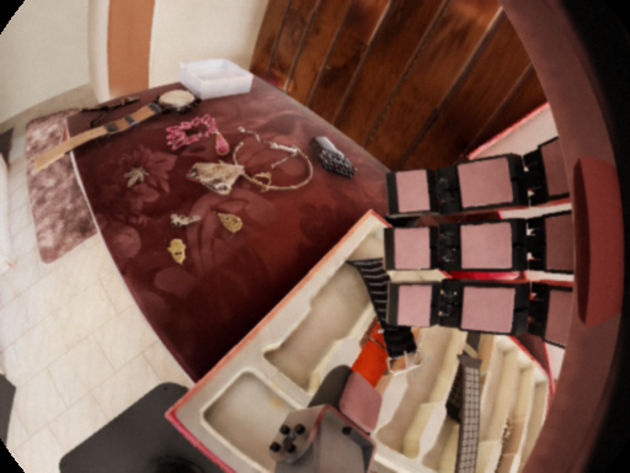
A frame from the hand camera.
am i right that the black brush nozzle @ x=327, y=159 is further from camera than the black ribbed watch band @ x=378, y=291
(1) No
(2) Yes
(2)

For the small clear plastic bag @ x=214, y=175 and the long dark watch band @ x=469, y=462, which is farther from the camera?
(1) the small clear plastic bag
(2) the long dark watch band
(1)

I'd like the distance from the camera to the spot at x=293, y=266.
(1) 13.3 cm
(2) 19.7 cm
(2)

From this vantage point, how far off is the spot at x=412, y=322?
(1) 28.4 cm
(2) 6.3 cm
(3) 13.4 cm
(3)

